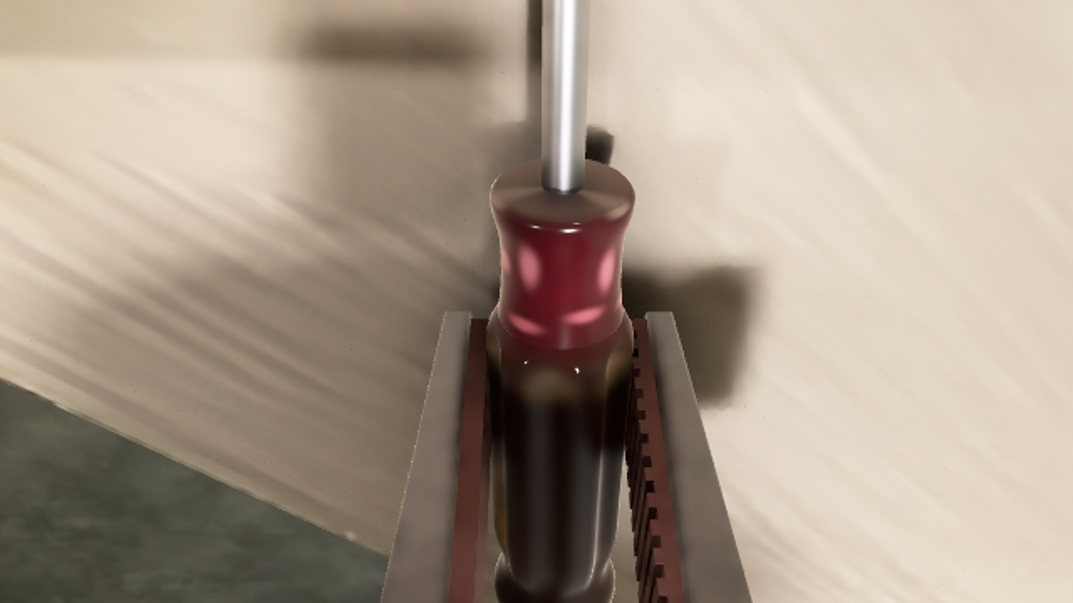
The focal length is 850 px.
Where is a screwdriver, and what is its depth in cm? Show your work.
Pixel: (559, 332)
Endpoints: (499, 300), (621, 302)
Apparent size = sqrt((621 - 499)^2 + (302 - 300)^2) = 122 px
Actual size: about 1.8 cm
Distance from the camera = focal length * actual size / apparent size = 850 * 1.8 / 122 = 12.5 cm
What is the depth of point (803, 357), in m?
0.155
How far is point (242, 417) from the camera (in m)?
0.165
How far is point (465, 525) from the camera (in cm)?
10.8
